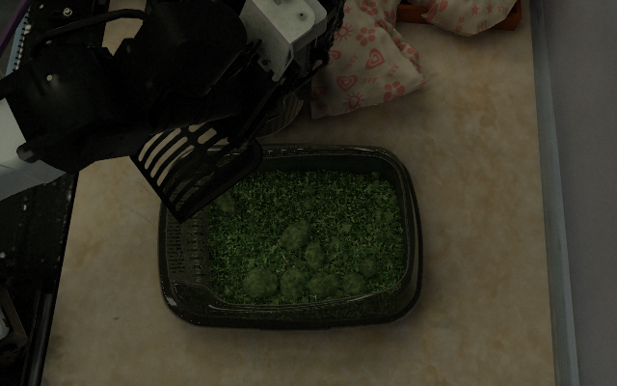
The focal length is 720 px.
The estimated depth of the green cat litter @ (354, 215) from the camera is 41.6 inches.
Seen from the camera, the litter box @ (385, 311) lies at a depth of 37.0 inches.
The 3D distance between the green cat litter @ (354, 215) and the litter box @ (385, 311) comes to 6.7 inches.
The distance from the camera to the slotted litter scoop @ (234, 174) is 27.6 inches.
The distance between the camera and the point at (197, 340) comes out to 38.9 inches.
